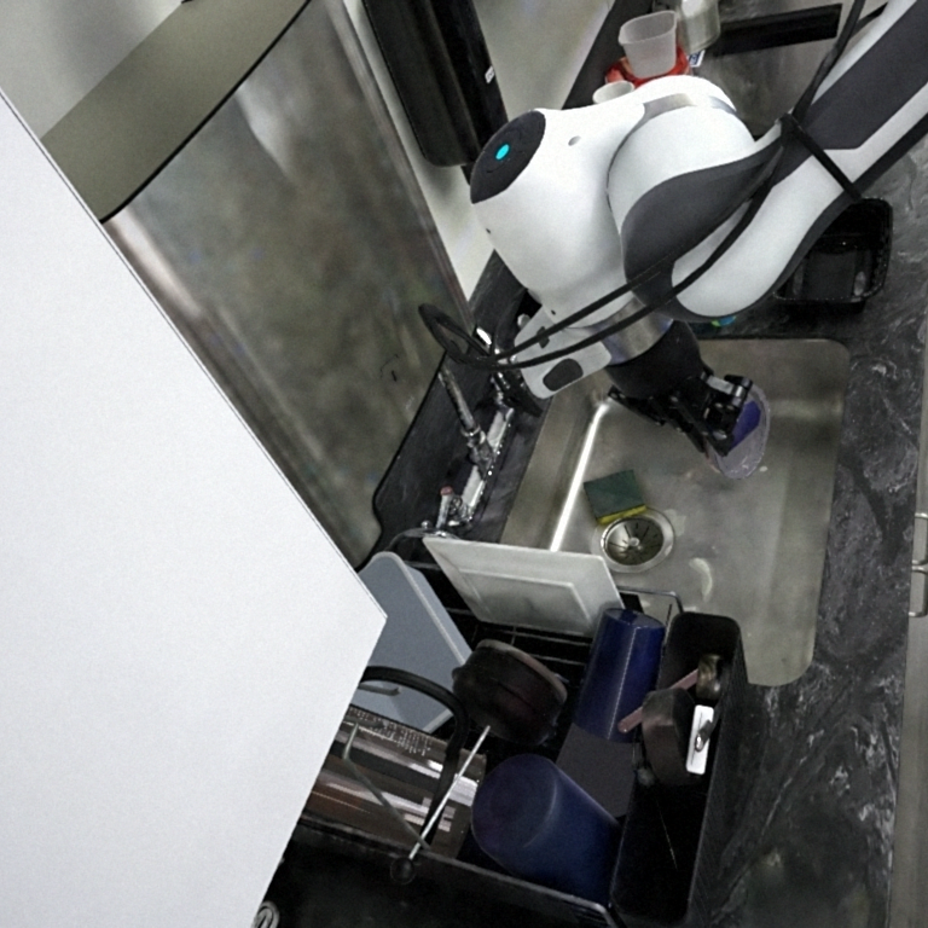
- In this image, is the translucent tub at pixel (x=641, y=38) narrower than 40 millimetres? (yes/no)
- no
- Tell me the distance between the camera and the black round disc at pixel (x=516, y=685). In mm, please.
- 762 millimetres
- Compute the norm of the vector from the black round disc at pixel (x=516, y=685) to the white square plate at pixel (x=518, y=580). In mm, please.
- 112 millimetres
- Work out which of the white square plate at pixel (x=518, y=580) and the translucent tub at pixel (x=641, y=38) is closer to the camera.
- the white square plate
